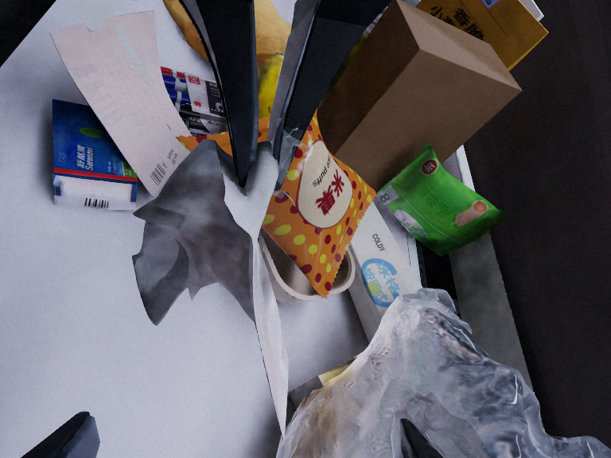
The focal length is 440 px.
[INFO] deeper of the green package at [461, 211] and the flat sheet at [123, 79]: The green package.
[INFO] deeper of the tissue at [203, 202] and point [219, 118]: Point [219, 118].
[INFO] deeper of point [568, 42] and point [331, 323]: Point [568, 42].
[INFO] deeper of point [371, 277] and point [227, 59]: Point [371, 277].
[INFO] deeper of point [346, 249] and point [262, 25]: Point [262, 25].
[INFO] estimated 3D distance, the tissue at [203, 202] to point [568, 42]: 73.5 centimetres.
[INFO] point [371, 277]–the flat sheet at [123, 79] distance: 35.0 centimetres.
